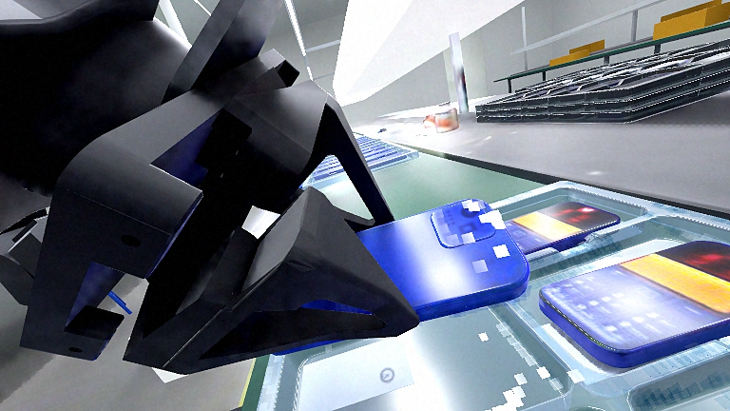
Question: Please tell me the depth of the tray located at (395, 161) as seen from the camera.
Answer: 0.681 m or so.

Question: Need depth of the small container located at (446, 115) from the camera.
Answer: The depth is 0.830 m.

Question: Which would the camera see as farther away: the spot at (148, 297) or the spot at (519, 131)?
Answer: I think the spot at (519, 131).

Question: If you stretched a string from the tray located at (395, 161) straight to the small container located at (446, 115), how long would it be?
Answer: About 0.297 m, straight-line.

